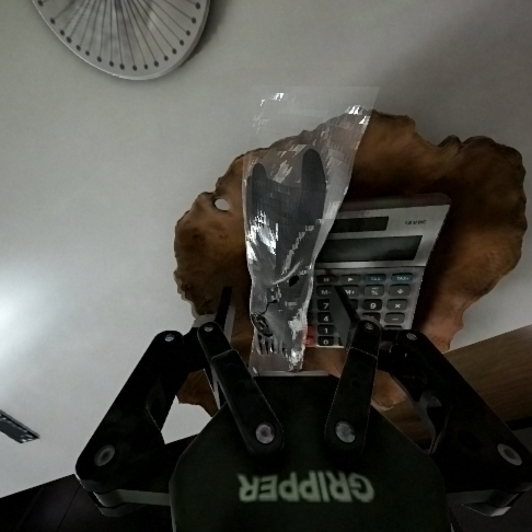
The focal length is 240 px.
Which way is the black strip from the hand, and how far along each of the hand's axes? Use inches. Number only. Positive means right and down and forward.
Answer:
[-14.1, 9.7, 1.4]
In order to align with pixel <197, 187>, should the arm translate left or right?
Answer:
left
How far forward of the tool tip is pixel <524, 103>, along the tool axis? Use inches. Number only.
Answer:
2.1
